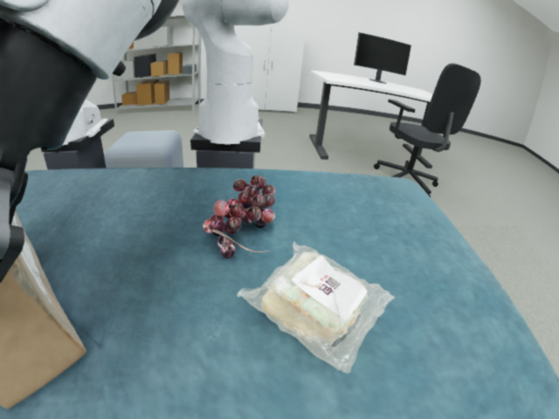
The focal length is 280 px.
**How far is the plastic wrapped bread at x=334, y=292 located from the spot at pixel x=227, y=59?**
Roughly 0.518 m

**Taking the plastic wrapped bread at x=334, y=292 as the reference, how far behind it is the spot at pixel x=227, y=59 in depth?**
Roughly 0.279 m

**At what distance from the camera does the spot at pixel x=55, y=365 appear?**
Roughly 0.179 m

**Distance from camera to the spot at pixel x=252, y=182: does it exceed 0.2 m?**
Yes

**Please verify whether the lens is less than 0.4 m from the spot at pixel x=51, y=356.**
Yes

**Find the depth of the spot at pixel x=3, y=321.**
Roughly 0.124 m

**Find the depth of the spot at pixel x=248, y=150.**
Roughly 0.657 m

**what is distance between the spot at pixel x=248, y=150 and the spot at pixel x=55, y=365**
Roughly 0.579 m

